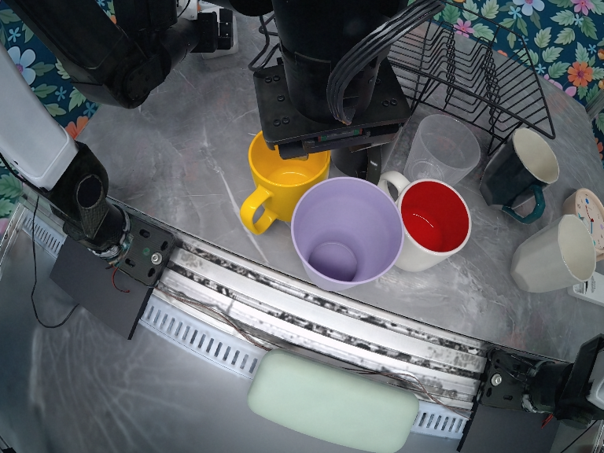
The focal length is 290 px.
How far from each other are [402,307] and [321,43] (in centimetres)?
29.0

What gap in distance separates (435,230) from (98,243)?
0.413 meters

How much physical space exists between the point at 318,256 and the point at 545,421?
41.2 centimetres

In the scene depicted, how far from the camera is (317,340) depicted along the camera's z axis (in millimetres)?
299

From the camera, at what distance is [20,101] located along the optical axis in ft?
0.420

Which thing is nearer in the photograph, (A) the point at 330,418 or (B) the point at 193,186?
(A) the point at 330,418

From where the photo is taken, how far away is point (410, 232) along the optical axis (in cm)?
33.8

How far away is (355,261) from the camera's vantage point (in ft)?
1.081

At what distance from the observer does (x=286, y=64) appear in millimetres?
137

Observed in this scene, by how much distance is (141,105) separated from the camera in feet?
1.434

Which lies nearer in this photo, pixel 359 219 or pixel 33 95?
pixel 33 95

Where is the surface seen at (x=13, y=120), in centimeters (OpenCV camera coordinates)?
(-22.2, -8.2, 12.8)

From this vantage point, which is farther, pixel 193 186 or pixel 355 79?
pixel 193 186

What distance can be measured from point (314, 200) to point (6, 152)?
0.887ft

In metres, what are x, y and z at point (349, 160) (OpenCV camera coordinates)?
(0.059, -0.081, 0.344)

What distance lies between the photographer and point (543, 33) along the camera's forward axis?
42.3cm

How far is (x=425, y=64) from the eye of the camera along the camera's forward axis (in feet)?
1.567
